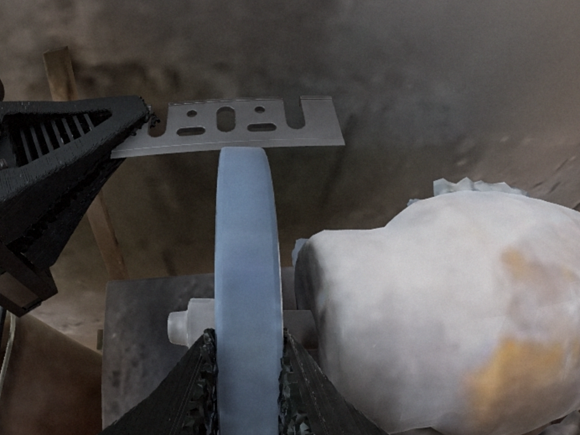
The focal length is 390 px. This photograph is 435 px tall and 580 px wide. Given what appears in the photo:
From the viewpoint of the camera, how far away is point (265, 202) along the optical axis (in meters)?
0.097

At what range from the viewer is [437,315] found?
0.104m

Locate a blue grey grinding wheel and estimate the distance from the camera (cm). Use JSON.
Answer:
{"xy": [250, 377], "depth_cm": 7.8}

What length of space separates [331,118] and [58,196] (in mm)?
113

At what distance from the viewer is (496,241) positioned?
114mm

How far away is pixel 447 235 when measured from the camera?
0.121 meters

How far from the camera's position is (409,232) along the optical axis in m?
0.132

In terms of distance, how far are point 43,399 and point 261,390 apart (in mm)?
254

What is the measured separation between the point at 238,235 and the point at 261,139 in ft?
0.231

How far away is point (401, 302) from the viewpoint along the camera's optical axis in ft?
0.348

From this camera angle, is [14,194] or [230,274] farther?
[14,194]

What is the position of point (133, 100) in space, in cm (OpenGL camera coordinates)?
(-6.6, 5.1, -15.4)

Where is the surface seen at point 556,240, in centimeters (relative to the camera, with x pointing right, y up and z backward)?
(9.4, -0.7, -11.6)

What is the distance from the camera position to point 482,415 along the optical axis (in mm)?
99

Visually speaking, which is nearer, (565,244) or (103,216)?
(565,244)

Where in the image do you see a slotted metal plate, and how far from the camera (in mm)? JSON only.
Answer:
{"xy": [245, 111], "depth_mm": 158}

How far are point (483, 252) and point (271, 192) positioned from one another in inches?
2.65

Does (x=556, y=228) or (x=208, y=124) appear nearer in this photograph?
(x=556, y=228)

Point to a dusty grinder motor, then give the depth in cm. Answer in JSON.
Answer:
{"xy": [533, 308], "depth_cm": 10.0}

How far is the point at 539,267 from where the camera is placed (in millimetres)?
107
